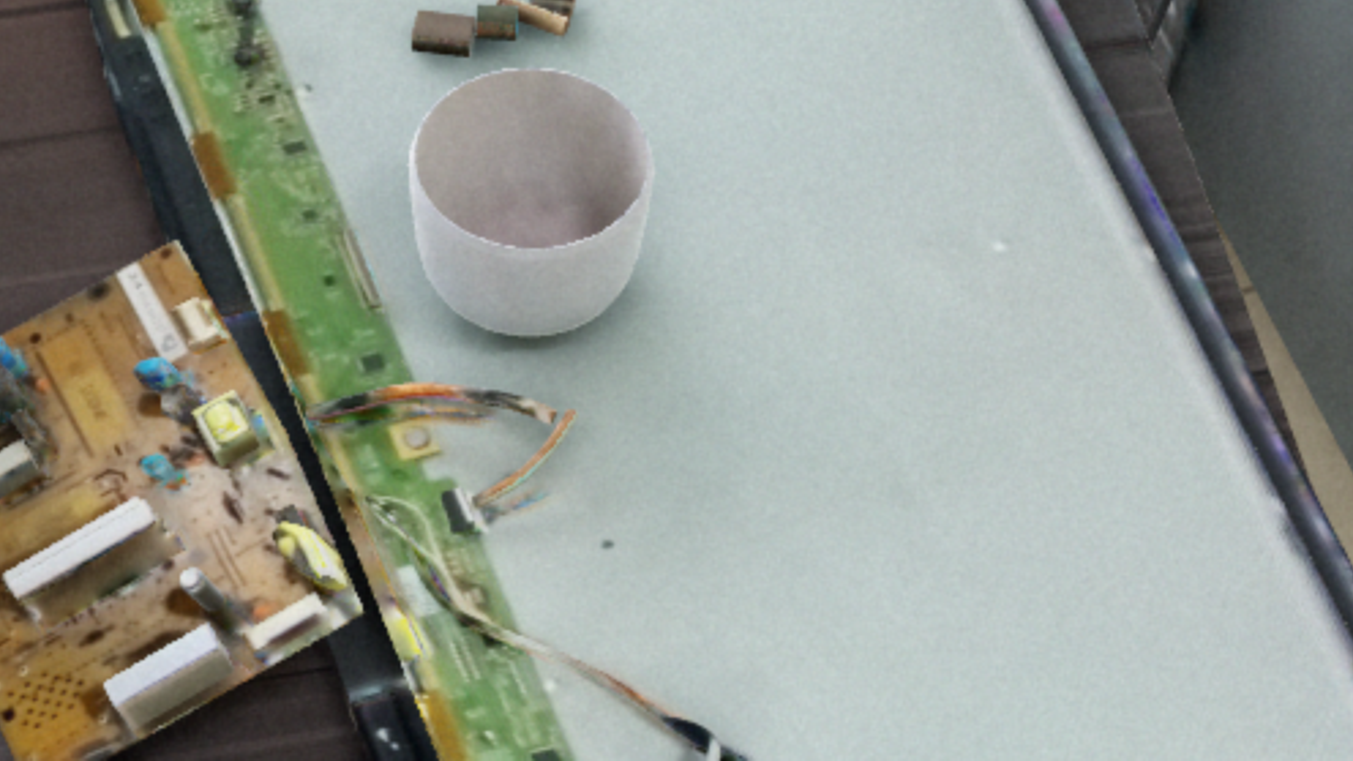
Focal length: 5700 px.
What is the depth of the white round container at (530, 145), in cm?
190.7
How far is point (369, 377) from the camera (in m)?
1.866
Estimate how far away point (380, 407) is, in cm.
185.8
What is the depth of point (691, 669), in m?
1.794
